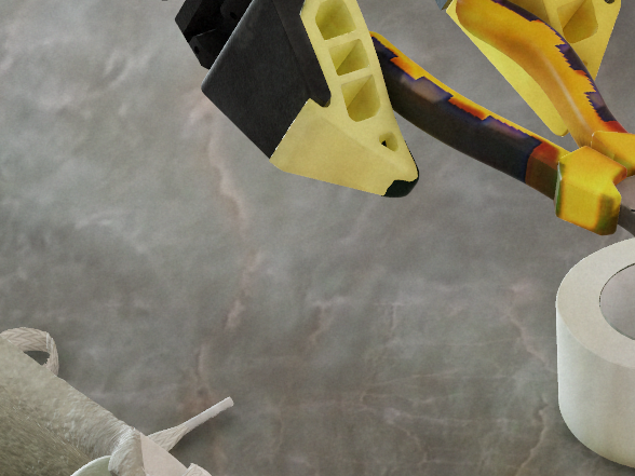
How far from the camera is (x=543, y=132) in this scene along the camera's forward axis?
51.61 inches

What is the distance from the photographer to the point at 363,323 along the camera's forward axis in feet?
4.052

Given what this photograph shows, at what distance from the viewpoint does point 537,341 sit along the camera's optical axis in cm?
122.3

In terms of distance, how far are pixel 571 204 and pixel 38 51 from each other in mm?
305

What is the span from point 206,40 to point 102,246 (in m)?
0.115

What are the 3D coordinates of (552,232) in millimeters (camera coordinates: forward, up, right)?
(1267, 2, 71)

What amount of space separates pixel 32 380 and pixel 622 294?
20.6 centimetres

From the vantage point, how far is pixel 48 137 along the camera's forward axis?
4.347ft

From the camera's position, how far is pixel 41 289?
1.258m

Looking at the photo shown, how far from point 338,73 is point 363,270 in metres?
0.115

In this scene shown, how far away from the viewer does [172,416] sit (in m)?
1.204

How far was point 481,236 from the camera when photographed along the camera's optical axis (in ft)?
4.157

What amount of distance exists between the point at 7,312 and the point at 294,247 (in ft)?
0.295

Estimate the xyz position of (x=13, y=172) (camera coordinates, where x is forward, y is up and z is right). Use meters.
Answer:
(1.310, 0.021, -0.096)

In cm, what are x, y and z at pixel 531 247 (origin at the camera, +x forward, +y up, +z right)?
(126.1, -0.3, 6.5)

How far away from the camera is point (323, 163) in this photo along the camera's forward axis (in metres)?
1.150

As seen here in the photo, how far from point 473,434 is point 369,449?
3.0 cm

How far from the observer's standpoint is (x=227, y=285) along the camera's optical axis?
1254 mm

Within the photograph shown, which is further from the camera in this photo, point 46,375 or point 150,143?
point 150,143
